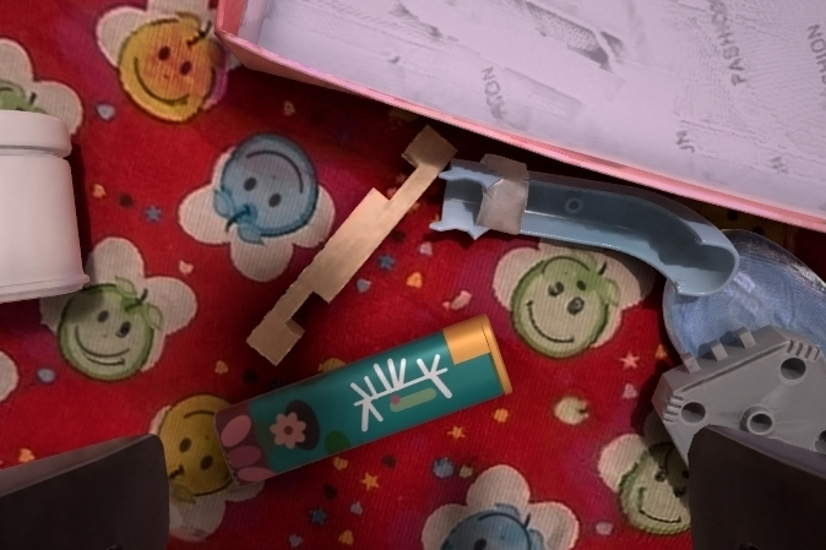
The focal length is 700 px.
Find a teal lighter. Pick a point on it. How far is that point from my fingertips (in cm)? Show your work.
Where the fingertips would meet: at (428, 473), depth ~ 8.7 cm
Teal lighter: at (477, 365), depth ~ 18.7 cm
Ahead = object depth - fingertip depth = 18.7 - 8.7 = 10.0 cm
Right of the fingertips ~ 1.6 cm
Down from the fingertips ~ 0.2 cm
Straight-line distance = sqrt(ahead**2 + right**2 + down**2) = sqrt(10.0**2 + 1.6**2 + 0.2**2) = 10.1 cm
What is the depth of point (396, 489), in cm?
20.0
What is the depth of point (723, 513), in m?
0.077
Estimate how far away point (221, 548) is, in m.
0.199
